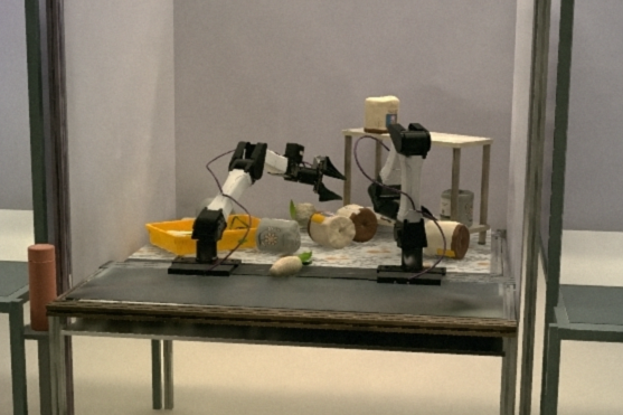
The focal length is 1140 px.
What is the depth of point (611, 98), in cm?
394.5
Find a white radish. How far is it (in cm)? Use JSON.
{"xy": [277, 267], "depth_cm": 327.6}
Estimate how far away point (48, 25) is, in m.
3.04
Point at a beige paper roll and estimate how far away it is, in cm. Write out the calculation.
Location: (375, 111)
Edge pixels: (380, 133), (382, 97)
Apparent span = sqrt((382 - 380)^2 + (133 - 97)^2) = 36 px
Actual span: about 11.7 cm
Depth = focal length * actual span / apparent span = 1140 * 11.7 / 36 = 370.5 cm
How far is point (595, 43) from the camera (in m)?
3.92
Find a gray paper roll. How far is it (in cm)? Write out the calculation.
Location: (283, 241)
Edge pixels: (255, 235), (300, 235)
Apparent span = 300 - 255 = 45 px
Actual span: about 14.6 cm
Depth = focal length * actual span / apparent span = 1140 * 14.6 / 45 = 369.9 cm
